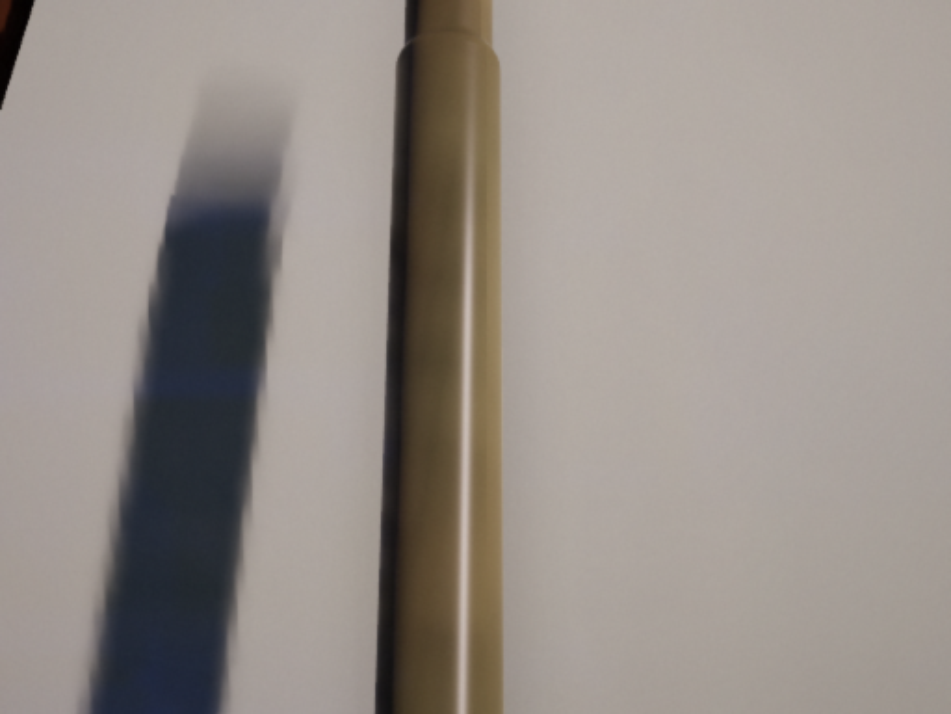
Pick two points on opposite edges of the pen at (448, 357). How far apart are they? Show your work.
Actual size ≈ 1.0 cm
Edges: (386, 357), (503, 357)
Apparent size = 503 - 386 = 117 px
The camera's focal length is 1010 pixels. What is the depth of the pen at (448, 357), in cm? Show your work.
Depth = focal length * actual size / apparent size = 1010 * 1.0 / 117 = 8.6 cm
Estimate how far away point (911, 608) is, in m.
0.117
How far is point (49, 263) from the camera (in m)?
0.128
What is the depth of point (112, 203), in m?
0.130
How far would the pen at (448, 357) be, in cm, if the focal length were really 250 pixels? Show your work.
Depth = focal length * actual size / apparent size = 250 * 1.0 / 117 = 2.1 cm
